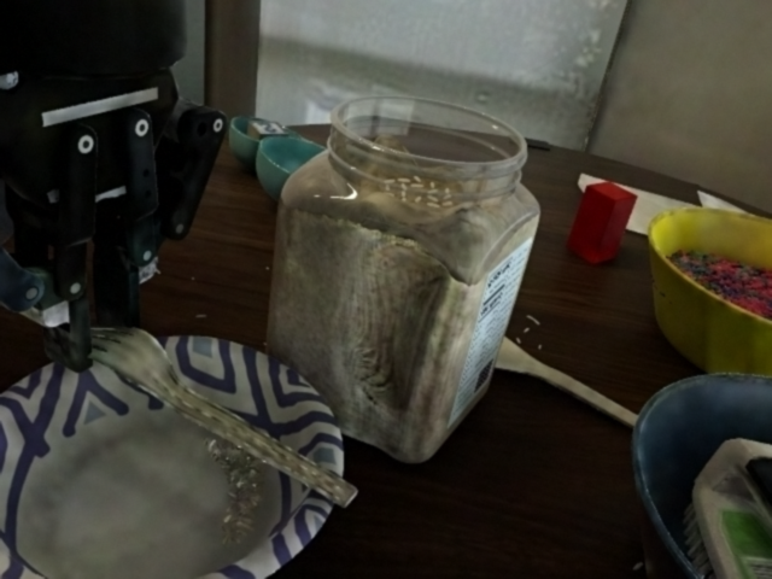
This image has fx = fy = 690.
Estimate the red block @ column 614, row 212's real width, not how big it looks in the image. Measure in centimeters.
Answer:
4.1
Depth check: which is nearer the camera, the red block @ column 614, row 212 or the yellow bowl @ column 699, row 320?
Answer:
yellow bowl
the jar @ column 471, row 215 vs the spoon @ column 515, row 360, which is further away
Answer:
spoon
